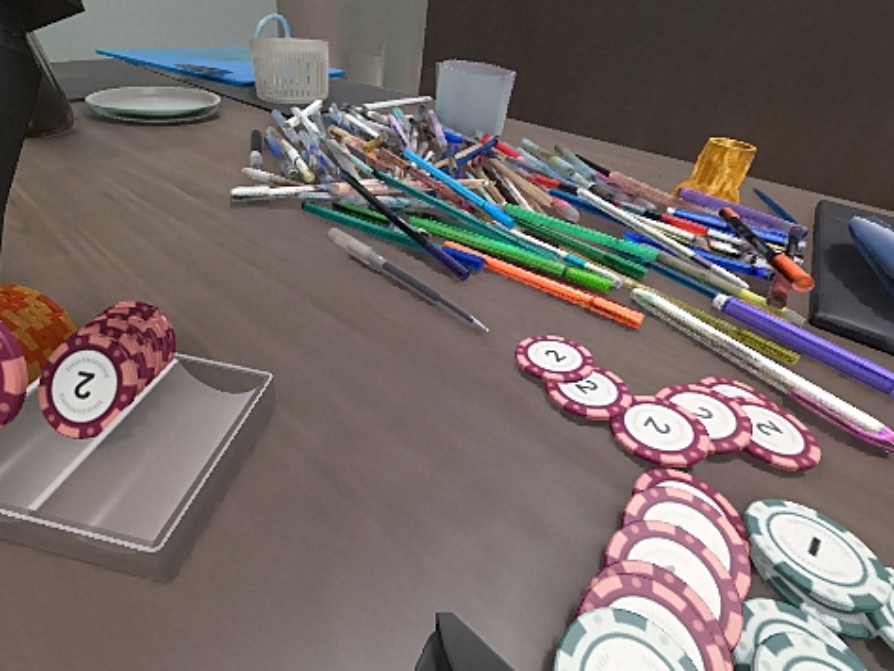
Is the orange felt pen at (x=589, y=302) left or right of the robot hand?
right

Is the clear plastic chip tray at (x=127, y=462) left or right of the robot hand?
left

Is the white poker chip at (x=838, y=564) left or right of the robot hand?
right

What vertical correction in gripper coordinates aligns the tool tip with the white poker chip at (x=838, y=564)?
down: 3.1 cm

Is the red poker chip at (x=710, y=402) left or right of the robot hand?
right

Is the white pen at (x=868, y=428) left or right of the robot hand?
right

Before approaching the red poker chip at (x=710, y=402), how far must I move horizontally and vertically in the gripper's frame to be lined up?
right: 13.6 cm, then up: 1.1 cm

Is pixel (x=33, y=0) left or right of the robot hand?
left

